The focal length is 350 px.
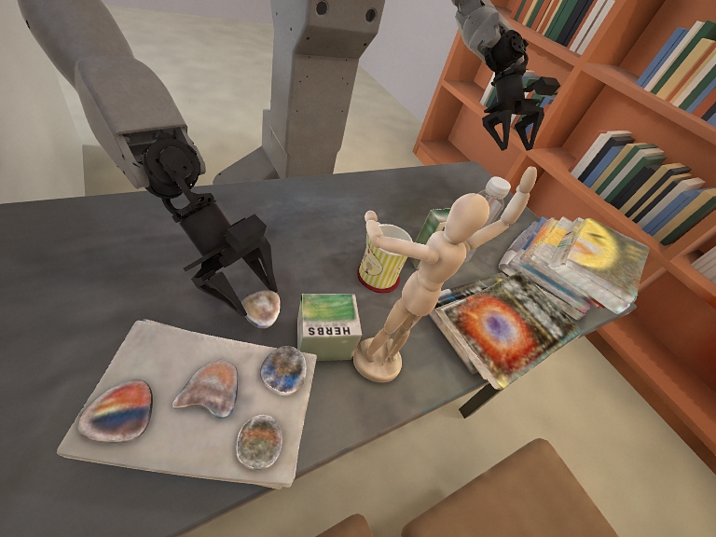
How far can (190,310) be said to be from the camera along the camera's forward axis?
1.817ft

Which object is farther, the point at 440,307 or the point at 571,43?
the point at 571,43

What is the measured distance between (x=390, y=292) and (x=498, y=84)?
1.748ft

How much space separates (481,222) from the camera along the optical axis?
13.38 inches

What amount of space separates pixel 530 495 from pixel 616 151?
1481 mm

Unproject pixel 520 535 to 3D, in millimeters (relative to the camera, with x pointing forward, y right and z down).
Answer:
(717, 331, 543)

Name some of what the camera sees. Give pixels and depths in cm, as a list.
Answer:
- wooden artist mannequin [424,291]: 39.8 cm
- dark book [522,335]: 60.7 cm

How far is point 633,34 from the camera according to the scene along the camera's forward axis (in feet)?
4.999

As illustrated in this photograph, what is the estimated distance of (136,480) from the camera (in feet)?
1.306

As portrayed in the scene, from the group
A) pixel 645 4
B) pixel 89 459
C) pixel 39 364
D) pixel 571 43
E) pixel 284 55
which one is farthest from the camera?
pixel 571 43

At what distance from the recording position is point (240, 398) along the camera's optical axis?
1.333 ft

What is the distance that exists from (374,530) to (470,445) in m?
0.449

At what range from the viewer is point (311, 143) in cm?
104.2

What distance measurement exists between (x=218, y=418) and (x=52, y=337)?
0.289 m

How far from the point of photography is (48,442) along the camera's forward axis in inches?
15.88

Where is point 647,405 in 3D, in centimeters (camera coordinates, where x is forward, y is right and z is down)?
(157.8, 129.5, 61.1)

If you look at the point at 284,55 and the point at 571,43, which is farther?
the point at 571,43

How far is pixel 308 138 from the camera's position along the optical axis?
102.5 cm
